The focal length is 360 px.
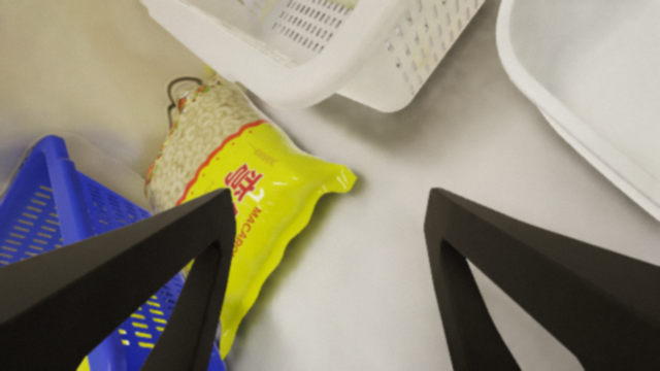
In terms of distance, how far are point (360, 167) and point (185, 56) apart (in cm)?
20.0

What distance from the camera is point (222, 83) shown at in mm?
307

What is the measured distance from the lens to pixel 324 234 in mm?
241

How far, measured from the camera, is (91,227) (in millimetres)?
212

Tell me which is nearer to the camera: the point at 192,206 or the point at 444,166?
the point at 192,206

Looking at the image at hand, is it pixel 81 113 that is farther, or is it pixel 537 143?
pixel 81 113

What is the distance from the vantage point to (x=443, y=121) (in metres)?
0.217

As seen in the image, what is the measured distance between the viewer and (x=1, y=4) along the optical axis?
0.238m

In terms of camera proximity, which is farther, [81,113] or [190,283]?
[81,113]

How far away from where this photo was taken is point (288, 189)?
0.721ft

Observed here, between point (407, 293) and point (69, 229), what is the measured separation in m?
0.199

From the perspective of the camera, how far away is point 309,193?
0.225 m

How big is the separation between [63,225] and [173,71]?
163 mm

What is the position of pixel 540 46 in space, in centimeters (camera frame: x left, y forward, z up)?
(-9.8, 16.8, 6.5)

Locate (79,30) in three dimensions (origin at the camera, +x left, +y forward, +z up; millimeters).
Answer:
(188, 271, 117)

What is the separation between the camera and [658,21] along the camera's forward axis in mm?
165

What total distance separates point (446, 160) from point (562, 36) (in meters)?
0.081

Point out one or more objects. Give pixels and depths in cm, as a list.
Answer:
- blue plastic basket (70, 202): 22.4 cm
- white plastic basket (256, 59): 16.0 cm
